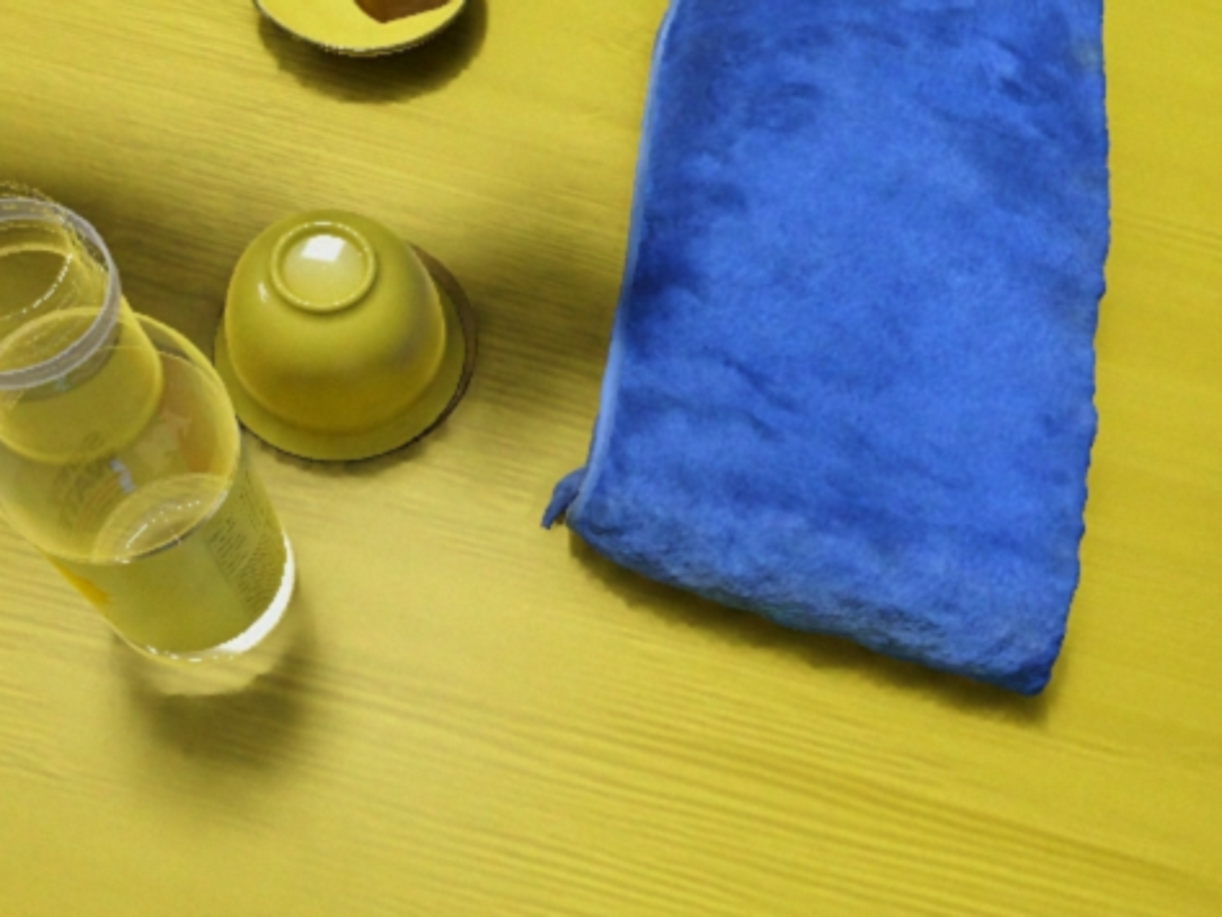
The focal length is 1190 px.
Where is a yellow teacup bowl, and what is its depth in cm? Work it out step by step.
Position in the image: (365, 383)
Edges: (303, 459), (382, 223)
Size in the image = √((382 − 303)² + (459 − 223)²) = 249 px
Physical size ≈ 8.5 cm
Depth = focal length × physical size ÷ size in the image = 1190 × 8.5 ÷ 249 = 40.6 cm
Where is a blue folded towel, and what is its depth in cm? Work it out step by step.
Position in the image: (949, 166)
Edges: (628, 246), (1095, 355)
Size in the image = √((1095 − 628)² + (355 − 246)²) = 480 px
Physical size ≈ 17.5 cm
Depth = focal length × physical size ÷ size in the image = 1190 × 17.5 ÷ 480 = 43.4 cm
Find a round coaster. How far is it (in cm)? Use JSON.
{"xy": [468, 313], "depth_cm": 44.3}
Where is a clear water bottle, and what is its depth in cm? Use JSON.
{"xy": [60, 453], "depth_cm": 26.3}
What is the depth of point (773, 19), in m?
0.47
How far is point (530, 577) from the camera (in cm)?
41.5
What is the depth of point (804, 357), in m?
0.42
